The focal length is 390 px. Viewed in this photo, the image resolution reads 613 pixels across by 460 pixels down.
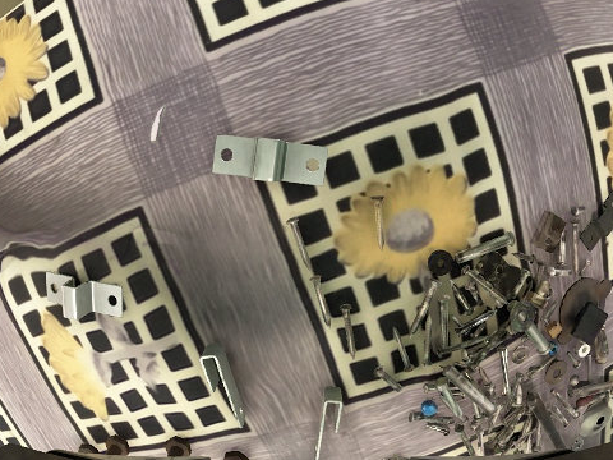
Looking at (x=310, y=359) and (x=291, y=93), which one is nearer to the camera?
(x=291, y=93)

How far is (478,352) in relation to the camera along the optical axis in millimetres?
176

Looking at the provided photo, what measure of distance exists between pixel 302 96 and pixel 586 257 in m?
0.170

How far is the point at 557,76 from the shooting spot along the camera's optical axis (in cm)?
15.9

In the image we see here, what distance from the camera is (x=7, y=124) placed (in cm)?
16.3

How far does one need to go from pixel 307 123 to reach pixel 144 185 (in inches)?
3.13

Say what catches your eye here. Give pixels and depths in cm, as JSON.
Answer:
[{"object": "bent metal hook", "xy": [330, 394], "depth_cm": 17.9}]

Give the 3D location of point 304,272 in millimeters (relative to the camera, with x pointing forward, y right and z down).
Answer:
(176, -1, 19)

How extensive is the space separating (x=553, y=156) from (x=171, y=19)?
19.5 centimetres

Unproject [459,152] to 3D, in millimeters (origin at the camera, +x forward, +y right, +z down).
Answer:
(166, 69, -36)

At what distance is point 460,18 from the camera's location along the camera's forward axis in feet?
0.511

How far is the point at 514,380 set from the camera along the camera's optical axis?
0.608 ft

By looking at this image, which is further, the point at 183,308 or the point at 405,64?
the point at 183,308

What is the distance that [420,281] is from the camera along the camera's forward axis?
0.176 meters

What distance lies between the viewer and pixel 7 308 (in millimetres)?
183

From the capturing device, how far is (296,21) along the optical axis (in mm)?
156

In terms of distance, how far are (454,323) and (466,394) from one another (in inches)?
1.49
